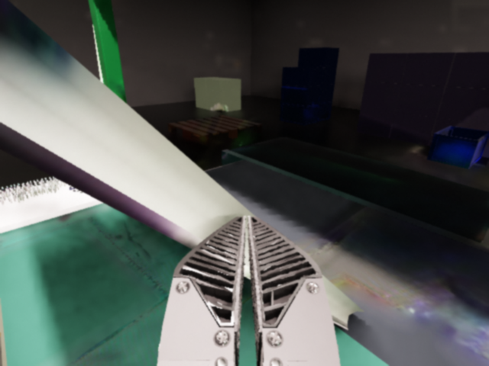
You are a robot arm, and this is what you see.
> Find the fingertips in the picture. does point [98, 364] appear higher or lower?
lower
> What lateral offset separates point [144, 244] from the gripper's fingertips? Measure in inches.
left: 7.8 inches
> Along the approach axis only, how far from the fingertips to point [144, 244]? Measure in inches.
about 10.6 inches
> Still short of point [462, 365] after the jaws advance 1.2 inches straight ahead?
yes
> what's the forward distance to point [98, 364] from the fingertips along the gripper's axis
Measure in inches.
about 1.5 inches
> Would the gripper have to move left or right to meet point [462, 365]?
right
